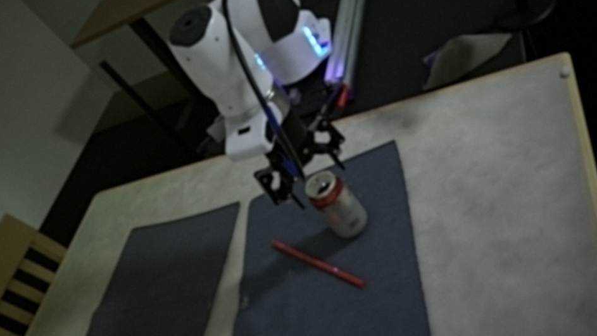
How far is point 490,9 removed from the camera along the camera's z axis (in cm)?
122.1

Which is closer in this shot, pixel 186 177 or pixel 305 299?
pixel 305 299

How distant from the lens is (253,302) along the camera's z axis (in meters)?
0.992

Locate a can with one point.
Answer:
[344, 223]

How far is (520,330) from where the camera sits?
2.363 ft

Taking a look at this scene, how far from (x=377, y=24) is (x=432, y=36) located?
19.8cm

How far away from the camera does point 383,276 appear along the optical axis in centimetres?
88.2

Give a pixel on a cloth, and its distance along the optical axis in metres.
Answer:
[444,69], 1.138 metres

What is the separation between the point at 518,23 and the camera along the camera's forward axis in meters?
1.129

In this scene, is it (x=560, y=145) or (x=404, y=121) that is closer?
(x=560, y=145)

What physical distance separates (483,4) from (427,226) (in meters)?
0.602

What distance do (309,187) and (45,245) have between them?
90.6 centimetres

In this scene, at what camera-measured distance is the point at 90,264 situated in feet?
4.436

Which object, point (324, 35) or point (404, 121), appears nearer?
point (404, 121)

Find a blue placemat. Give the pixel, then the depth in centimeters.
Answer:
[187, 268], 114.7 centimeters

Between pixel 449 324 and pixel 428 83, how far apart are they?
1.797 feet

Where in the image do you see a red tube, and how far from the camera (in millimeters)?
(350, 278), 904 millimeters

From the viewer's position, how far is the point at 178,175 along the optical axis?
1.401 meters

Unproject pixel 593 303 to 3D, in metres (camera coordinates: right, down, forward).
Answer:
(0.362, 0.166, 0.695)

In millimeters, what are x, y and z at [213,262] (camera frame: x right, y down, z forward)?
(-166, 185, 1115)

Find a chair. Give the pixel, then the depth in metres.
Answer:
[9, 250], 1.426 metres

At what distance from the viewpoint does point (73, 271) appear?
137.4 centimetres
